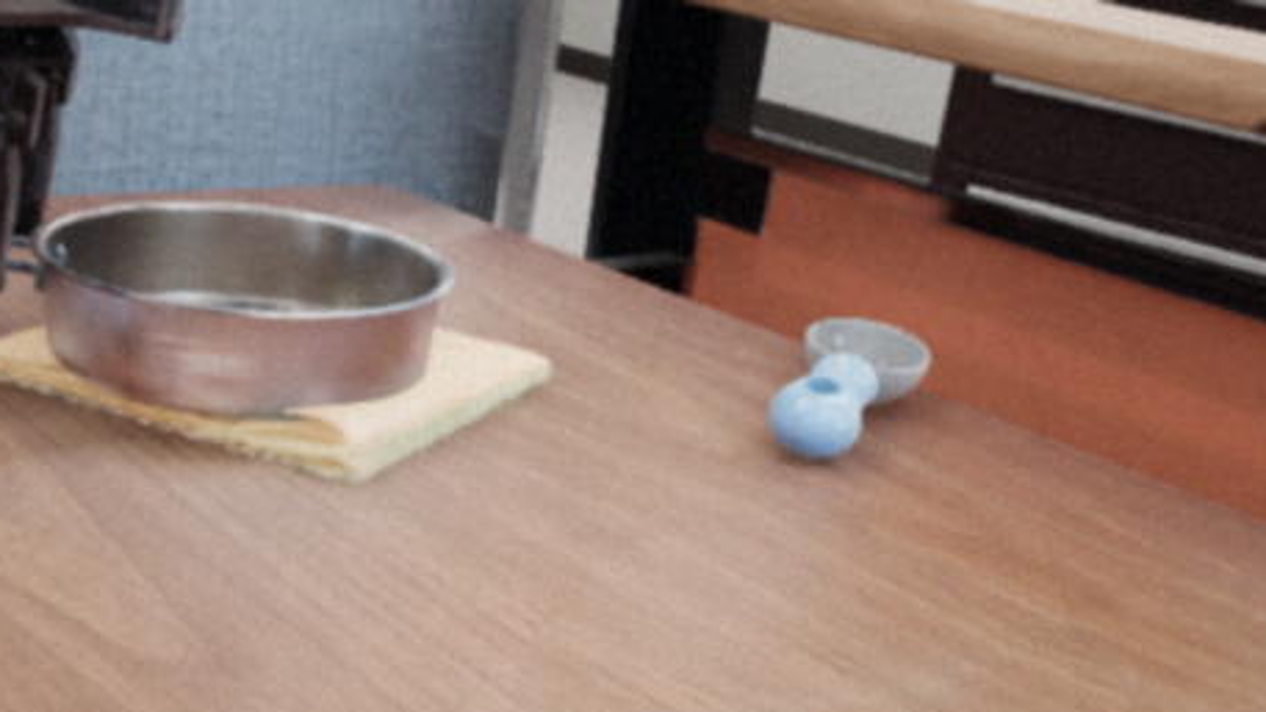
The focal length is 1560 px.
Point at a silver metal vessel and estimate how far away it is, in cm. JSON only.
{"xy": [281, 336], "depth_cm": 33.9}
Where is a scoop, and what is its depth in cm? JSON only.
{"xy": [821, 400], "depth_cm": 39.3}
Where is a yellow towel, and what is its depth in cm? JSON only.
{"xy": [378, 439], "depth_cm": 35.5}
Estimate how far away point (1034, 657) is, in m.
0.313
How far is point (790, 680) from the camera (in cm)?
28.8
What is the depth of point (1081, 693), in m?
0.302
